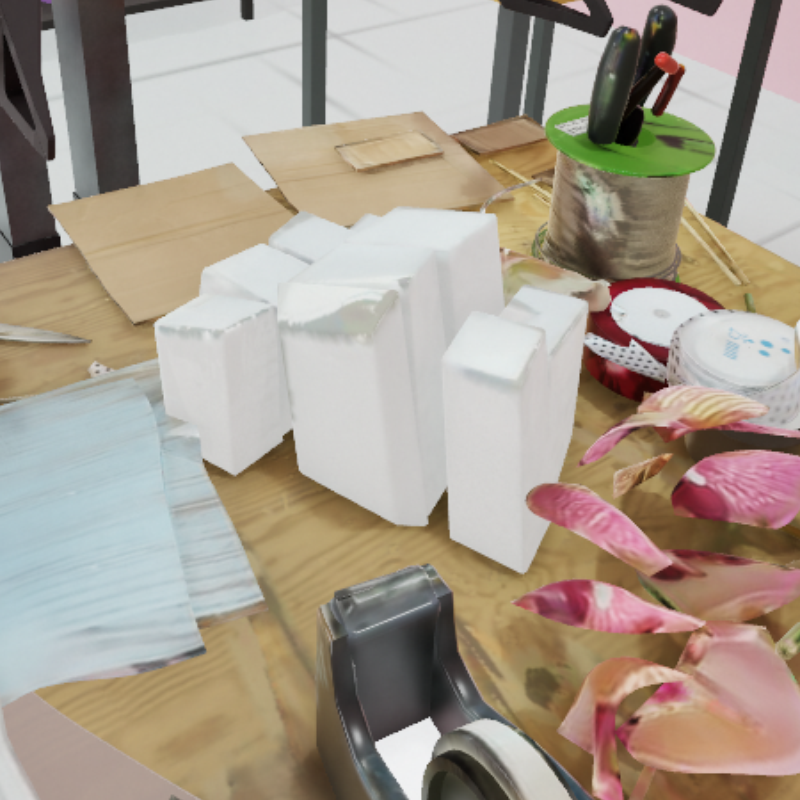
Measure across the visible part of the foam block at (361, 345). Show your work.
Actual span ≈ 12.7 cm
Endpoints: (360, 243), (364, 506)
Apparent span = √((364 - 360)² + (506 - 243)²) = 263 px
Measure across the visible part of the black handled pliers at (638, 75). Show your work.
Actual span ≈ 8.4 cm
Endpoints: (612, 142), (666, 5)
Apparent span = √((666 - 612)² + (142 - 5)²) = 147 px
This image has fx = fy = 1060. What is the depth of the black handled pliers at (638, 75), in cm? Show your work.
Depth = focal length · actual span / apparent span = 1060 · 8.4 / 147 = 60.6 cm
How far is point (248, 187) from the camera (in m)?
0.77
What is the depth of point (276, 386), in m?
0.53
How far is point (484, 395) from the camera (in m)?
0.46
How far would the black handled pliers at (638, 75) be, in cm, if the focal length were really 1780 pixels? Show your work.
Depth = focal length · actual span / apparent span = 1780 · 8.4 / 147 = 101.7 cm
